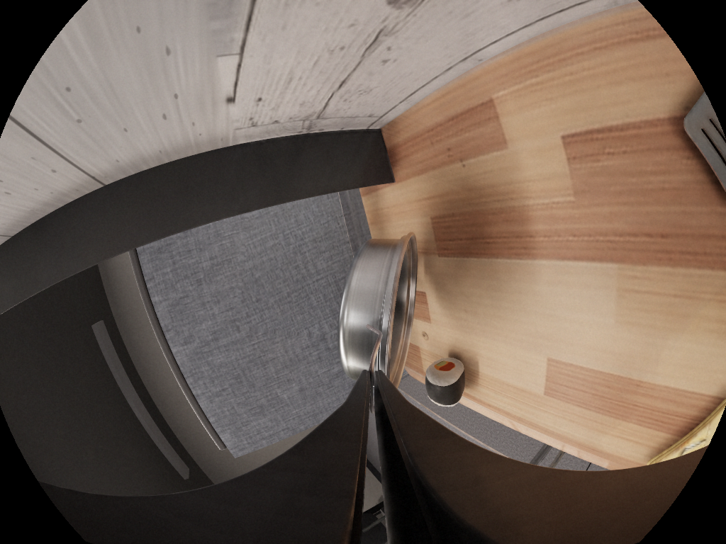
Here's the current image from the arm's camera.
Give the depth of the sushi near [444, 372] relative to the camera. 0.188 m
Now determine: the silver metal pot near [381, 285] or point [456, 149], which is farther from the camera? Point [456, 149]
Find the depth of point [476, 166]. 0.136 m
As seen in the photo, which lies farther from the camera: point [369, 335] or point [423, 371]? Point [423, 371]
